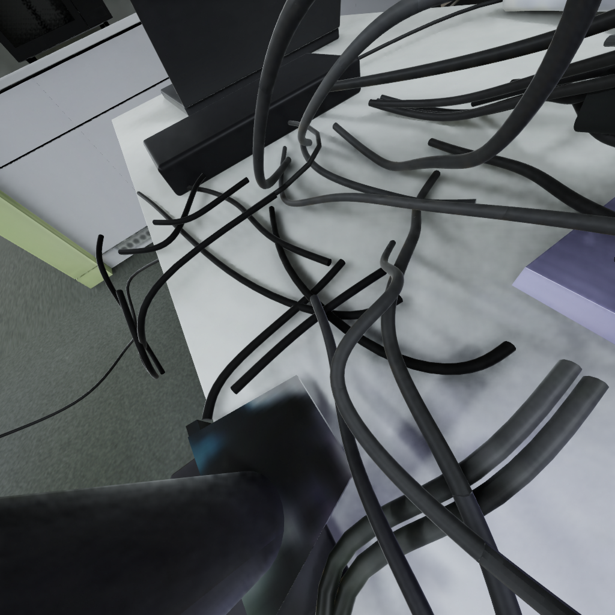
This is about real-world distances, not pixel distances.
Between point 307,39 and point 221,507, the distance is 67.2 centimeters.
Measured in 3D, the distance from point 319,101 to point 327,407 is 17.8 centimeters.
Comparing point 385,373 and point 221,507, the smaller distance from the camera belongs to point 221,507.
